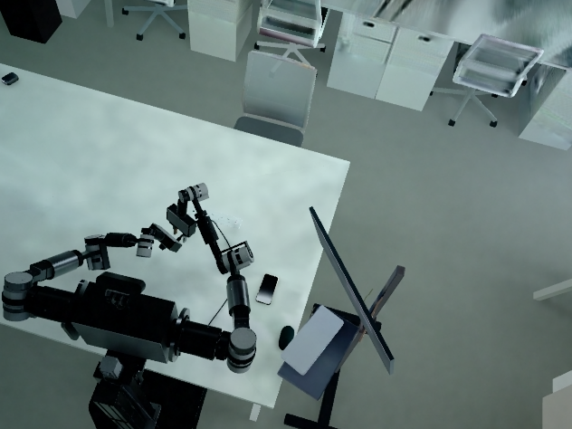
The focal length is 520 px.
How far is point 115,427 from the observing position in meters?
2.501

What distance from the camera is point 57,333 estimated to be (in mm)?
2288

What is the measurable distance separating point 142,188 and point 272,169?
0.705 m

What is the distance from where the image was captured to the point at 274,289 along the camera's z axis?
8.162 feet

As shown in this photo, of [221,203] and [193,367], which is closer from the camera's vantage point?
[193,367]

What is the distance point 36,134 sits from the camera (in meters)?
2.836

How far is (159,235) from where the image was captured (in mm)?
2195

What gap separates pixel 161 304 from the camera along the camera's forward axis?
6.225 feet

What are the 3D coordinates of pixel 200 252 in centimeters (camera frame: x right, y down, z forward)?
(-42.2, 19.0, 256.2)

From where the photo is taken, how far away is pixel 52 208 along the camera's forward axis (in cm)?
260.8

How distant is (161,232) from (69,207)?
70.0cm

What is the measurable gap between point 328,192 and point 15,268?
1595 millimetres

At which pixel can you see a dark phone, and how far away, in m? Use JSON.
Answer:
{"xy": [262, 295], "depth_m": 2.464}

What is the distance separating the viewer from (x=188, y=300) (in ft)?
7.962

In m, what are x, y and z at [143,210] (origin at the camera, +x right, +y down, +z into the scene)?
(-0.729, -0.021, 2.655)

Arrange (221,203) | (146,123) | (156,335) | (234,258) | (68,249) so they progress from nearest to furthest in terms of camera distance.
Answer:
(156,335) < (234,258) < (68,249) < (221,203) < (146,123)

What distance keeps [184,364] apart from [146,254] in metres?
0.540

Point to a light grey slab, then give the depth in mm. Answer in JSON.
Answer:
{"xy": [319, 332], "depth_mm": 2253}

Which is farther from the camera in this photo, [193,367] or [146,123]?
[146,123]
